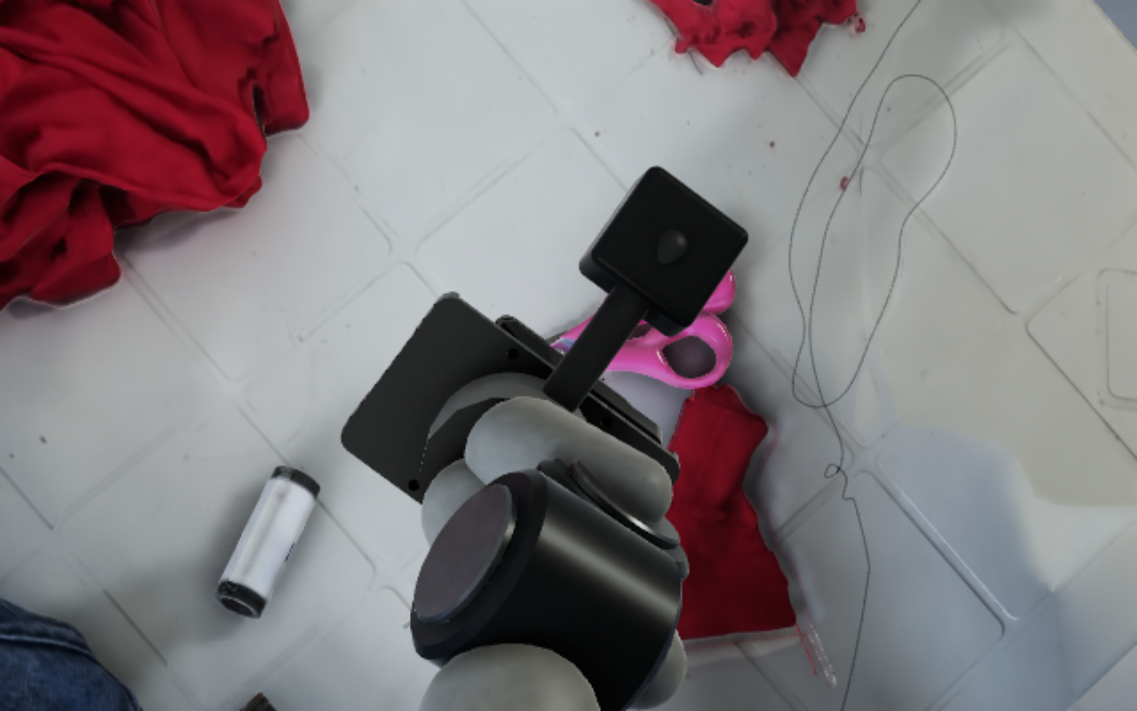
**Question:** I'm wondering whether the white thread spool at (272, 514) is less wide than 0.03 m. Reply YES or NO.
**Answer:** YES

